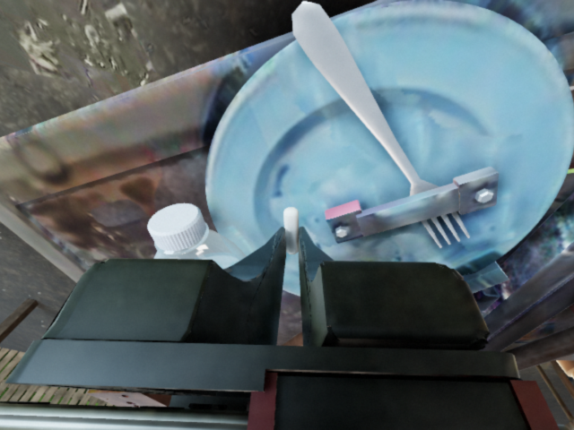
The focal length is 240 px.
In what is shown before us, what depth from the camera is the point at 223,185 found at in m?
0.153

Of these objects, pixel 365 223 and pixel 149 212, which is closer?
pixel 365 223

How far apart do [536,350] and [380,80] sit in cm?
27.8

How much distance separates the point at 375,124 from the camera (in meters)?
0.124

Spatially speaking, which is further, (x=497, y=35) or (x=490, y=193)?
(x=490, y=193)

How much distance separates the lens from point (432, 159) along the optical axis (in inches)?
5.60

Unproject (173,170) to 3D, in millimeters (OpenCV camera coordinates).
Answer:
(-80, -32, 173)

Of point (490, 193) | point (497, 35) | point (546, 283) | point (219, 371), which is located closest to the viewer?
point (219, 371)

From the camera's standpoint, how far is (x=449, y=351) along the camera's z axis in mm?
27

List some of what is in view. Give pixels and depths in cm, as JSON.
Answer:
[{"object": "long square steel tube", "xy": [535, 312], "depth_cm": 19.4}, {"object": "grey metal bracket", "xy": [369, 221], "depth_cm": 15.8}, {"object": "short square tube", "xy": [491, 272], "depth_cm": 17.9}, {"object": "steel fork", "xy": [328, 44], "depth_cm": 9.9}]

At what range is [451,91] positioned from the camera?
0.364 ft

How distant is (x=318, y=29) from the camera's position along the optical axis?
96 millimetres

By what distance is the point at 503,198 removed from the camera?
0.476ft

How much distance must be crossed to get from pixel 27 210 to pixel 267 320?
25.3 centimetres

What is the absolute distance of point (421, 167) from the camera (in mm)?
146

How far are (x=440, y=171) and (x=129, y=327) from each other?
0.554ft

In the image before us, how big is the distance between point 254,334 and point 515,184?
0.168m

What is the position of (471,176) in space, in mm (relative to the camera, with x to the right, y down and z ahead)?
(106, -22, 135)
